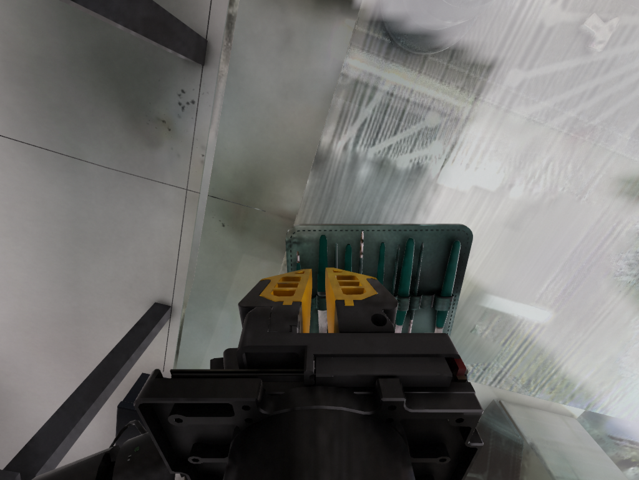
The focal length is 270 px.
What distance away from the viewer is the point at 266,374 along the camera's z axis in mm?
86

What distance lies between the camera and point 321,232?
0.19 m

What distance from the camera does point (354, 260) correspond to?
7.88 inches

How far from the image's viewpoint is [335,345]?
0.286ft

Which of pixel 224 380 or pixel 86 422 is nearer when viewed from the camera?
pixel 224 380

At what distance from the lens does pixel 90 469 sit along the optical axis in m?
0.19

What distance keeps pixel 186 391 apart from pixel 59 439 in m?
0.57

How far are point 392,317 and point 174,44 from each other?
50.1 centimetres

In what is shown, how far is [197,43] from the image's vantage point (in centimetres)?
47.1

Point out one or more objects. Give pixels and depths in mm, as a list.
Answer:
- dark green manicure case (425, 314): 219 mm

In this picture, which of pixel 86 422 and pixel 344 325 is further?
pixel 86 422

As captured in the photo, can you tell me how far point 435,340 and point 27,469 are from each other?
608mm

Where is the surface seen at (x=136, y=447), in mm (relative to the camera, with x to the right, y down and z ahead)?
(-134, 152, 201)

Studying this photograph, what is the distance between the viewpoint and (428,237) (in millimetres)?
193

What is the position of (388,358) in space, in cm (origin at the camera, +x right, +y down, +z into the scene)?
(2.1, 3.6, 8.5)

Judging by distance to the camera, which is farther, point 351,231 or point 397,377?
point 351,231

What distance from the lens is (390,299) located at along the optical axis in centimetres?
11.3
